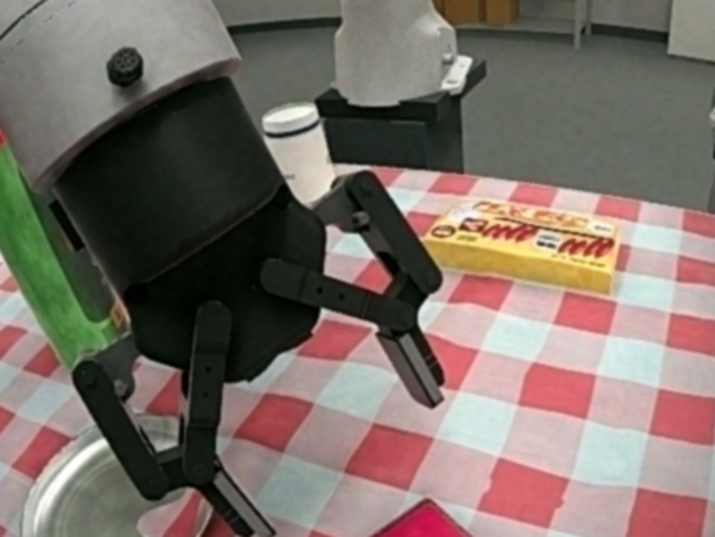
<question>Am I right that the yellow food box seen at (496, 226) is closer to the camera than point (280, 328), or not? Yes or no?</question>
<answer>No</answer>
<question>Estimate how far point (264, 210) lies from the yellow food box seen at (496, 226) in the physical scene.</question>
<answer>Approximately 11.8 inches</answer>
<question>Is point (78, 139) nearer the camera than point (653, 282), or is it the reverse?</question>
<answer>Point (78, 139)</answer>
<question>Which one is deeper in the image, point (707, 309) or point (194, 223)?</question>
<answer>Point (707, 309)</answer>
